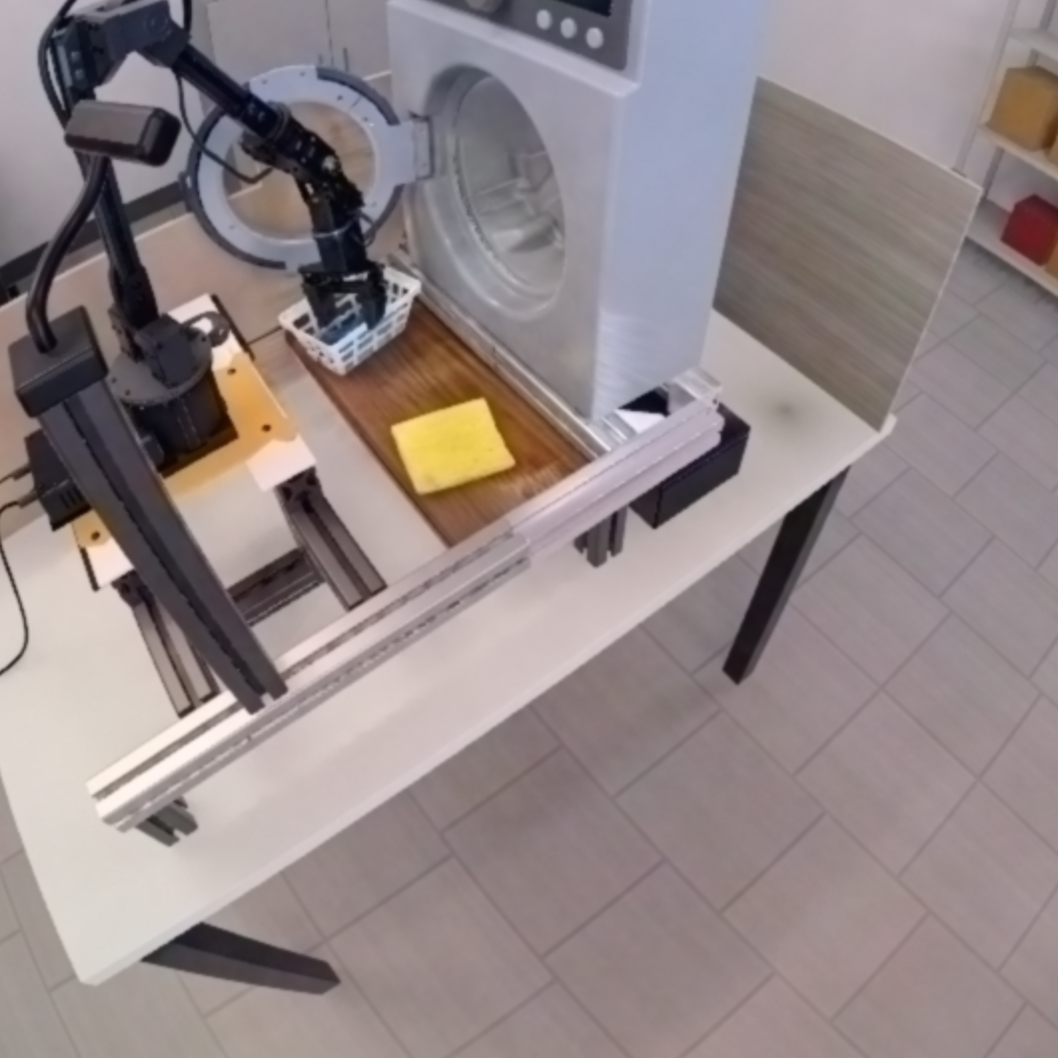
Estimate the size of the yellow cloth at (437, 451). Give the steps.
Real size ≈ 10.4 cm
Endpoints: (403, 463), (498, 431)
Size in the image = sqrt((498 - 403)^2 + (463 - 431)^2) = 100 px
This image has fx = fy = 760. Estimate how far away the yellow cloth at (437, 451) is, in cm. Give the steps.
Distance from the camera = focal length * real size / size in the image = 760 * 10.4 / 100 = 79.0 cm
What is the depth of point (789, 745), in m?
1.49
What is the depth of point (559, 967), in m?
1.18
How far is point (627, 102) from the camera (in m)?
0.50
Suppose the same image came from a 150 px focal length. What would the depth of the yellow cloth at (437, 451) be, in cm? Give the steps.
Distance from the camera = focal length * real size / size in the image = 150 * 10.4 / 100 = 15.6 cm
